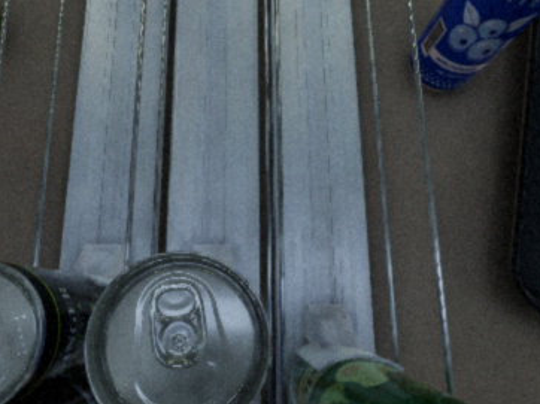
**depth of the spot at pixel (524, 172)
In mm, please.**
250 millimeters

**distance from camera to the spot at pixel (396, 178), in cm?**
27.0 centimeters

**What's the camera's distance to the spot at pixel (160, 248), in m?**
0.233 meters

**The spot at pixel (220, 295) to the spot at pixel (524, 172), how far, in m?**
0.244 meters

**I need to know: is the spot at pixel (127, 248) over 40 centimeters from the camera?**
no

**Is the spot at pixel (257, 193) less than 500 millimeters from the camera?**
yes

